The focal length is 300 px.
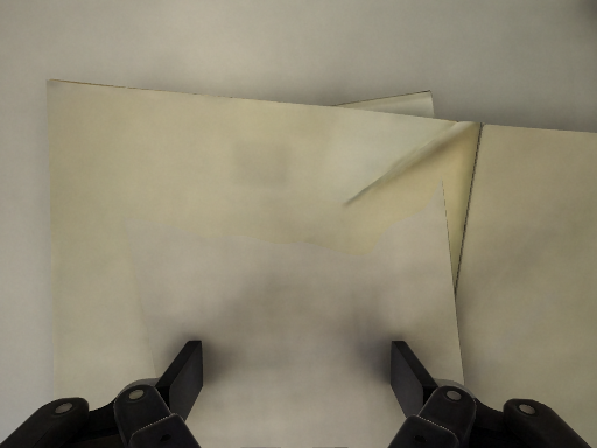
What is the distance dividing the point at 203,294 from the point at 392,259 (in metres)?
0.086

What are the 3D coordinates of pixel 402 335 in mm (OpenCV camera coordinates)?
(48, 51, 138)

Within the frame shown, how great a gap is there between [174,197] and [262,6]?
11.6 cm

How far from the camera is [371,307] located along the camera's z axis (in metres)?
0.137

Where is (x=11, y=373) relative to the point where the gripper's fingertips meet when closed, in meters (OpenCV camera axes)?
(-0.179, 0.032, 0.036)

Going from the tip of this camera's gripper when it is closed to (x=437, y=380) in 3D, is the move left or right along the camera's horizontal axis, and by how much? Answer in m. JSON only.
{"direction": "right", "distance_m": 0.052}

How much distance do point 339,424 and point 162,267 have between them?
0.357 feet

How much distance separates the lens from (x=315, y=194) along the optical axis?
5.16 inches

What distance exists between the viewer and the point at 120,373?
0.460ft

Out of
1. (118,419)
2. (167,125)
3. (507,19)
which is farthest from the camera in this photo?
(507,19)

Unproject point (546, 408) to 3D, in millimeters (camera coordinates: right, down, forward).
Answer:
(72, 54, 88)

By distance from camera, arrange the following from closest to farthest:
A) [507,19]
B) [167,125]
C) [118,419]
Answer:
[118,419], [167,125], [507,19]

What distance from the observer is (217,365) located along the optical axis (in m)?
0.138

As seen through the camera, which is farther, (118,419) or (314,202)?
(314,202)

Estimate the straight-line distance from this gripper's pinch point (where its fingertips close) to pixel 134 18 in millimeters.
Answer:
195

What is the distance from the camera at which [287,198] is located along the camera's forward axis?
13.1cm

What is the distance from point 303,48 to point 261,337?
5.97 inches

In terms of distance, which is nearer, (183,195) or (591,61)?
(183,195)

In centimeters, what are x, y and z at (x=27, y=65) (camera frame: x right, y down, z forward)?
(-15.0, -8.8, 16.8)

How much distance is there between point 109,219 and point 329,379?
12.2 centimetres

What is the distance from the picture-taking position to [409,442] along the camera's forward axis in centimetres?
7.0

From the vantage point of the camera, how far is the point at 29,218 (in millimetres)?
177

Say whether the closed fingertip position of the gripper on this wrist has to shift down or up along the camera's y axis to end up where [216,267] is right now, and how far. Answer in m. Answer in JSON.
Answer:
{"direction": "up", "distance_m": 0.042}

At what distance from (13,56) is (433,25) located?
23.1 cm

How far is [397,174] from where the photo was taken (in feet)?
0.428

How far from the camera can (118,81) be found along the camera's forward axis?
16.8 centimetres

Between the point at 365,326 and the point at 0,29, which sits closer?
the point at 365,326
